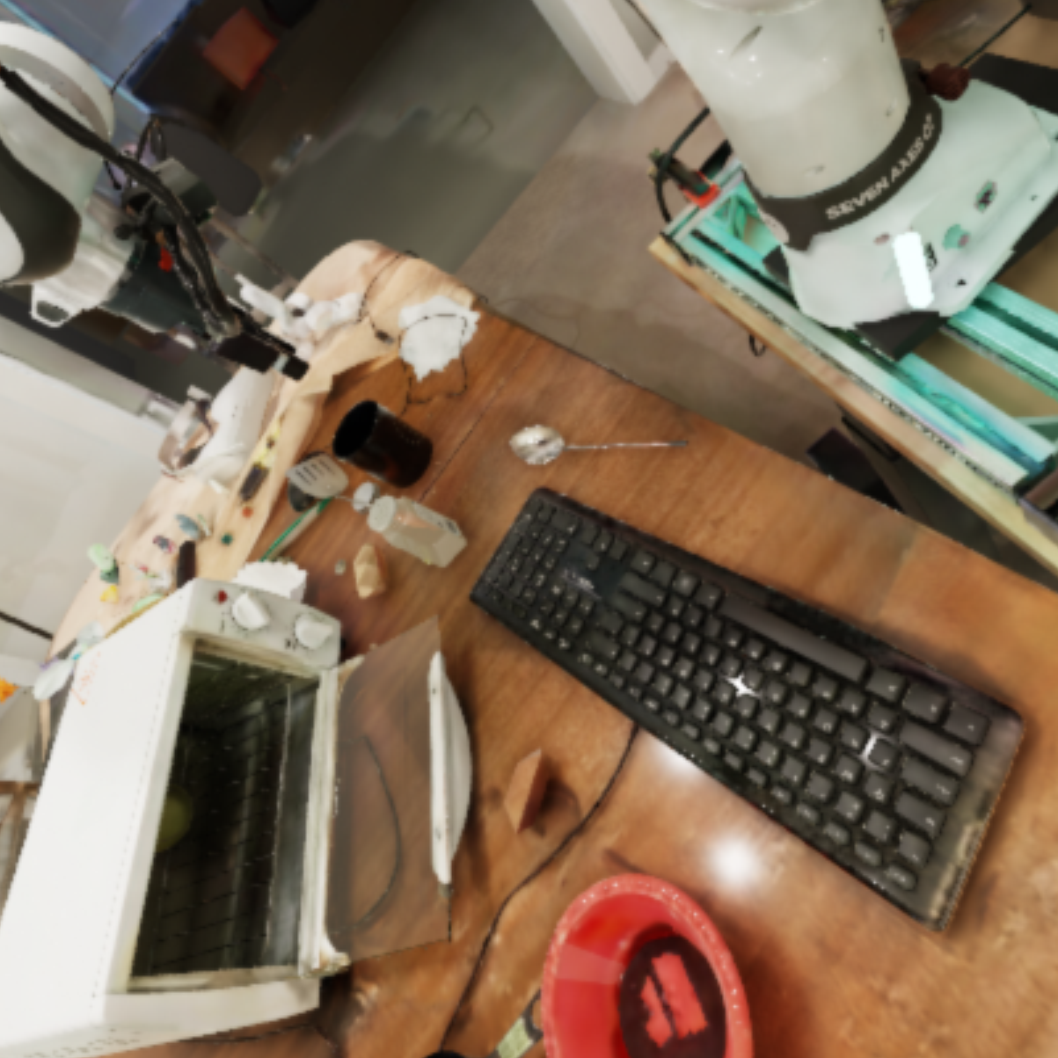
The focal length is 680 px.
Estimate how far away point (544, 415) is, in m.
0.784
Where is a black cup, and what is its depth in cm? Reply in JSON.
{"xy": [375, 434], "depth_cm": 80.9}
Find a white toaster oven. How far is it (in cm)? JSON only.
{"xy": [310, 782], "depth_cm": 69.5}
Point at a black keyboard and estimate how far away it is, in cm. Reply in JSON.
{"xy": [718, 658], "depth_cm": 51.5}
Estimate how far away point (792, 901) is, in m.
0.437
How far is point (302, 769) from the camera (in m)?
0.728
